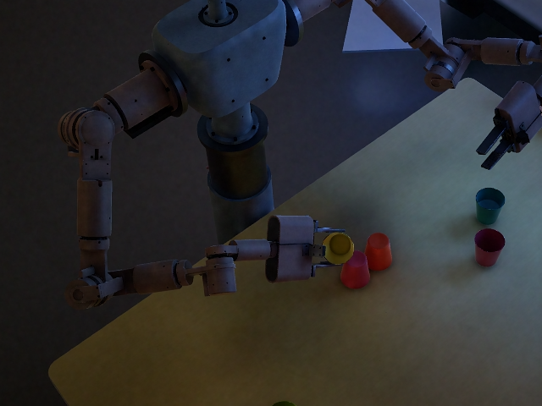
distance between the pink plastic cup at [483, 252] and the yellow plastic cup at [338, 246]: 0.38 m
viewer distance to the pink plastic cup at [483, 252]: 2.27 m
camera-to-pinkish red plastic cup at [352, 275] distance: 2.28 m
